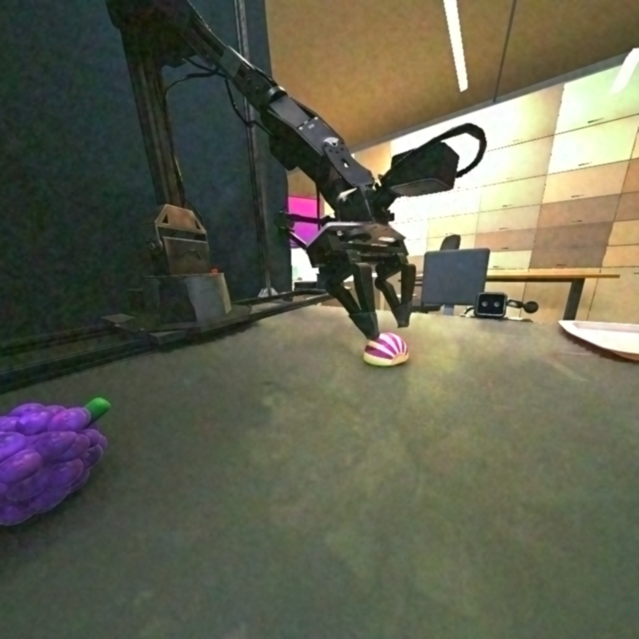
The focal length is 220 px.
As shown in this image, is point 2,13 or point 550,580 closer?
point 550,580

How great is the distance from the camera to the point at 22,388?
0.714 feet

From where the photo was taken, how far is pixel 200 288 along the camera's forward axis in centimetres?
34.8

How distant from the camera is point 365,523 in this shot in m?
0.093

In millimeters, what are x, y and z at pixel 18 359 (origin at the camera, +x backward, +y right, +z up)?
(-299, -417, -55)

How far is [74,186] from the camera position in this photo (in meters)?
0.417

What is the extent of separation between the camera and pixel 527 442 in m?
0.132

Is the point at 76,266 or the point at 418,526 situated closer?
the point at 418,526

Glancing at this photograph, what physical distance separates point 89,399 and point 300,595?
234 millimetres

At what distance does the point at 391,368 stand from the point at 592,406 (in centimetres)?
14.6

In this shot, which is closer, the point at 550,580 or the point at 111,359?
the point at 550,580

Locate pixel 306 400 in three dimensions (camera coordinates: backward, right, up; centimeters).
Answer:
(-18.1, -1.1, -6.8)

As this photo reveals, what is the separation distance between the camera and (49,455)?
0.093 metres

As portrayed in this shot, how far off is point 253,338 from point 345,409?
0.226 meters

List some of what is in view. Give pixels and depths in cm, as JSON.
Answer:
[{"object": "purple grapes", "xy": [41, 469], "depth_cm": 9.2}, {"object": "tray", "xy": [616, 339], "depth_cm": 28.2}, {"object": "office chair", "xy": [456, 278], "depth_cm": 163.0}]

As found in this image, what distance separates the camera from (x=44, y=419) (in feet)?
0.320

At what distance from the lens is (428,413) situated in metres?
0.161

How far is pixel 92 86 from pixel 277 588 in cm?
78.3
